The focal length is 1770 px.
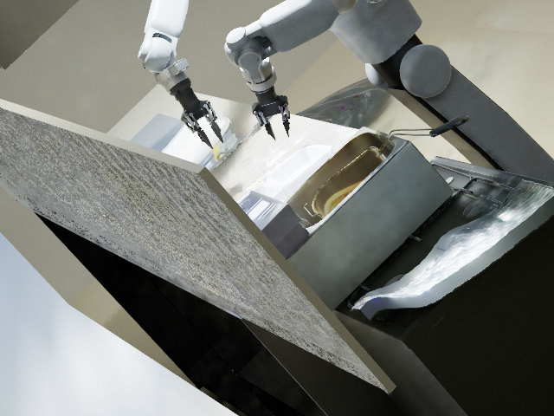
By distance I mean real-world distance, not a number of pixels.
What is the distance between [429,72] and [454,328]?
1.129m

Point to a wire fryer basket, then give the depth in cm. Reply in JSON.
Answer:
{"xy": [336, 185], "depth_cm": 423.6}

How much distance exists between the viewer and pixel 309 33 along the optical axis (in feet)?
13.915

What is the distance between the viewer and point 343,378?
4452 millimetres

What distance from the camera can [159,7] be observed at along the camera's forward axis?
4.917 m

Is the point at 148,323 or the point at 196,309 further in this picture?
the point at 148,323

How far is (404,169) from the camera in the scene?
4058mm

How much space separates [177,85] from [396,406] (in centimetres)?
106.9

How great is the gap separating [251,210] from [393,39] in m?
0.883

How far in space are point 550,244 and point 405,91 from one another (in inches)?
41.34

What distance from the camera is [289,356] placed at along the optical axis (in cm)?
438.6

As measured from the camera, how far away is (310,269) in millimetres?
4020

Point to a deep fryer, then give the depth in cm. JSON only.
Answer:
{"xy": [419, 189], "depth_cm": 408.0}

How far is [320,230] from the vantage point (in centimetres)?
401.2

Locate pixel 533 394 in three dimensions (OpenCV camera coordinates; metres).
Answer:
(0.569, 0.413, 3.919)

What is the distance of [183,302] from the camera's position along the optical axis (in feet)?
16.860

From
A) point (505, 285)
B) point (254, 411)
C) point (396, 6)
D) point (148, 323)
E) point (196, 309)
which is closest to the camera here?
point (505, 285)

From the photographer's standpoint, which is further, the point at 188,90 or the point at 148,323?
the point at 148,323

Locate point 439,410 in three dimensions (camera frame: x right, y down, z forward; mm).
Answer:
(374, 465, 4070)
